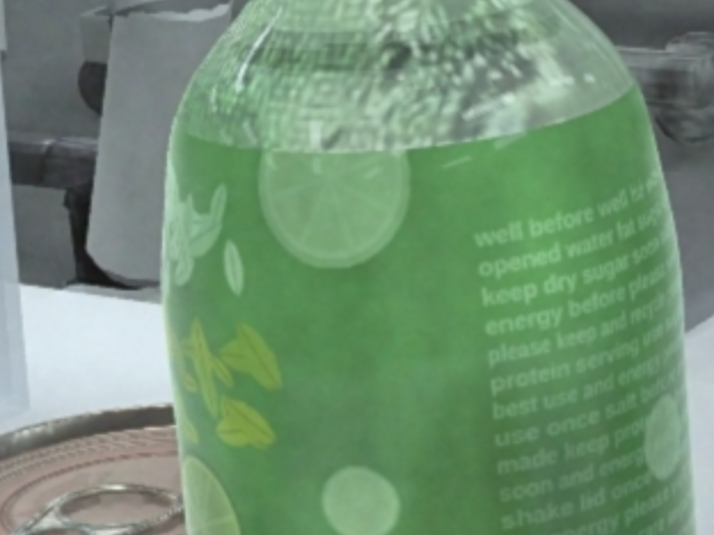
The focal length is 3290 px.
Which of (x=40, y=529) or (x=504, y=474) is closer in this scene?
(x=504, y=474)

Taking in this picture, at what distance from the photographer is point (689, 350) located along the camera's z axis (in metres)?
1.023

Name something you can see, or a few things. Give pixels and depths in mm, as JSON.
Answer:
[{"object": "green bottle", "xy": [506, 211], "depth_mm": 370}]

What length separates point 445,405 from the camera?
372 millimetres

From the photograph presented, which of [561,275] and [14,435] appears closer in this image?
[561,275]

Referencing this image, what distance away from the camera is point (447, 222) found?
1.209ft

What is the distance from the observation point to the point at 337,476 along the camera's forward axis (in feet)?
1.236

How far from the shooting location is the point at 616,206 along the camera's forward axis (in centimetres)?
37.9

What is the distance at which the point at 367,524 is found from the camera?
37.7 centimetres

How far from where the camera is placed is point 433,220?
0.368 m

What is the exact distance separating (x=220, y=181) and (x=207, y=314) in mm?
16

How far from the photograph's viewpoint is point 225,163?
377 millimetres

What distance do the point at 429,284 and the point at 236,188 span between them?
0.025 meters

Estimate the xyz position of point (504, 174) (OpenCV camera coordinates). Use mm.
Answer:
(17, -10, 370)

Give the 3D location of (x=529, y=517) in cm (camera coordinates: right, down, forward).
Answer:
(2.0, 2.9, 37.8)

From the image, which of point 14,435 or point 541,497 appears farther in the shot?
point 14,435

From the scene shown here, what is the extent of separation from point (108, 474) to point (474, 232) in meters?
0.188

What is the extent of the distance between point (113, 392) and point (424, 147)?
12.77 inches
